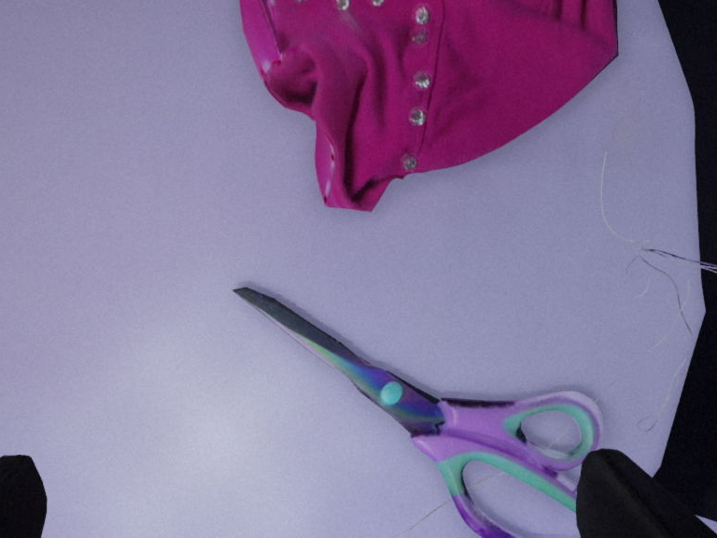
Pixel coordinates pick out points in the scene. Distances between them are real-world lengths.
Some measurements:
Query: How far is the spot at (496, 26) located from the spot at (370, 12)? Roughly is fine.
Result: Approx. 2 in
Query: checking depth order, the spot at (480, 430) or the spot at (370, 12) nearer the camera?
Result: The spot at (370, 12)
Query: Checking: how far is the spot at (419, 144) from my camera right now? Roughly is fine.
Result: Approx. 11 in
Query: i need the depth for the spot at (352, 65)
Roughly is fine.
Result: Approx. 9 in
Query: Estimate the distance that separates the spot at (419, 144) and the spot at (379, 59). Roughly is fine.
Result: Approx. 2 in
